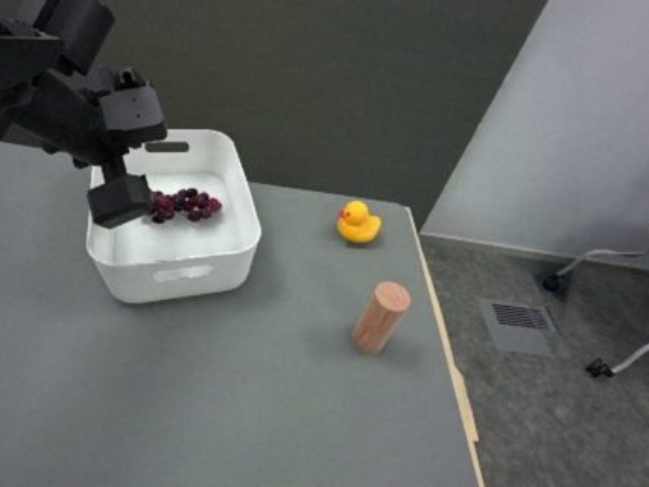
The spot at [573, 155] and the reddish brown wooden cylinder at [385, 296] differ in depth, and the closer of them is the reddish brown wooden cylinder at [385, 296].
Relative to the dark purple grapes at [175, 204], the spot at [174, 169] is further back by 3.6 in.
The yellow rubber duck at [365, 225] sits 25.9 in from the camera.
Relative to the camera, the spot at [315, 187] is deeper than the spot at [117, 387] by 45.5 in.
In camera coordinates, the spot at [493, 195] has a depth of 68.6 in.
From where the picture was taken, the spot at [60, 332] is about 17.6 in away.
